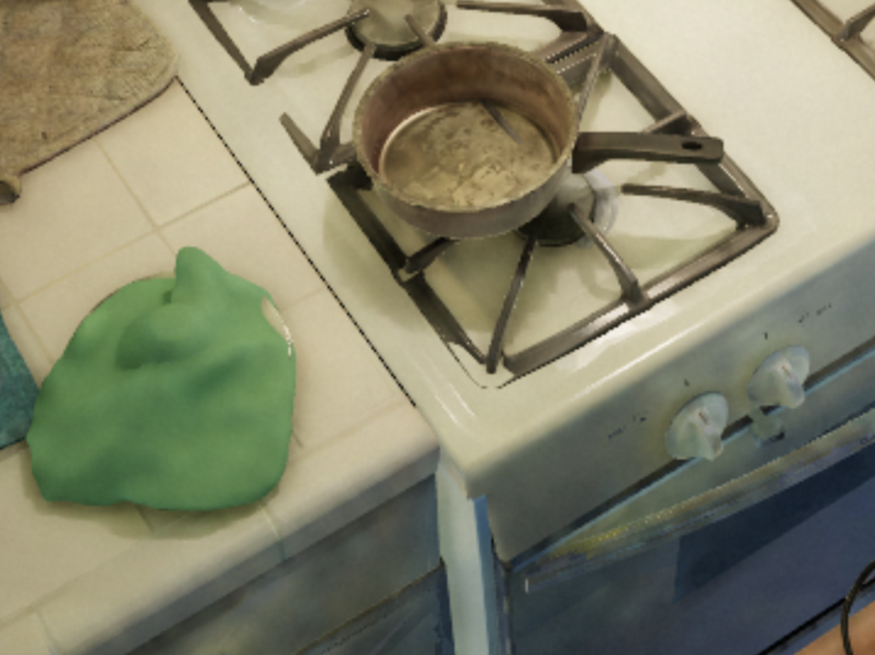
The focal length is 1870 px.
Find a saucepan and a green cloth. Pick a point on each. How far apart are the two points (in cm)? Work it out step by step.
Saucepan: pixel (485, 179), depth: about 138.0 cm
Green cloth: pixel (221, 392), depth: about 126.0 cm
Difference across the image: about 22.6 cm
Depth difference = 138.0 - 126.0 = 12.0 cm
Total distance = sqrt(difference across the image^2 + depth difference^2) = sqrt(22.6^2 + 12.0^2) = 25.6 cm
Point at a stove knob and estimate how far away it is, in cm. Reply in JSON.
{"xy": [780, 377], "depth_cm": 136.1}
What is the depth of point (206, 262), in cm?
130.1
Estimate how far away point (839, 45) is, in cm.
148.4
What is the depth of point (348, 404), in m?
1.288
